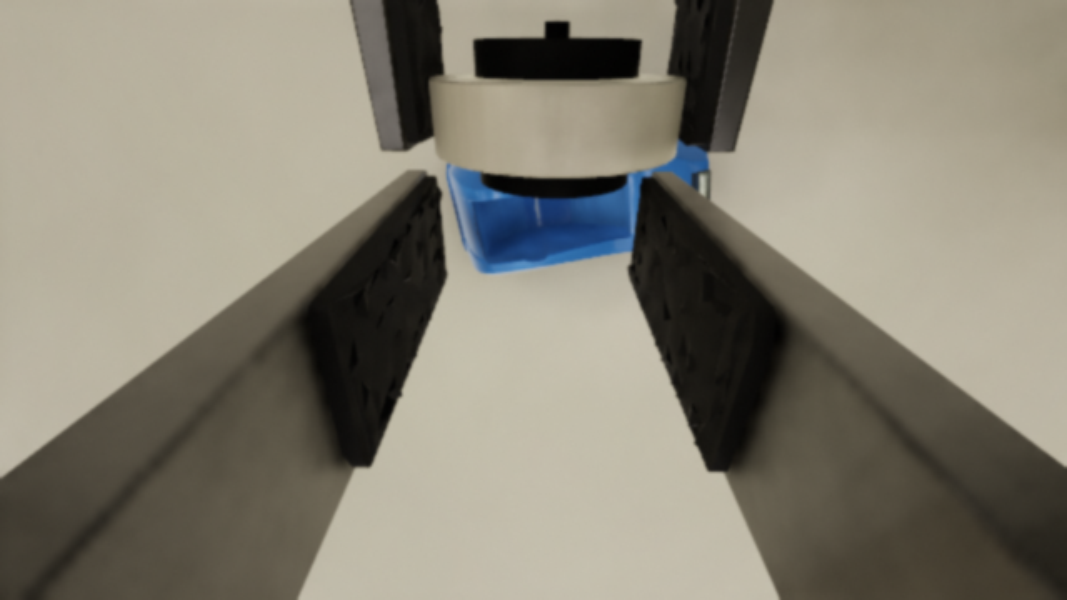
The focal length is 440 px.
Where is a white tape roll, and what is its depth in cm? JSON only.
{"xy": [587, 132], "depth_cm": 5.8}
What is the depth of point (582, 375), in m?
0.248
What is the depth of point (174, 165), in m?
0.194
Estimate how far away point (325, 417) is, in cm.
4.5
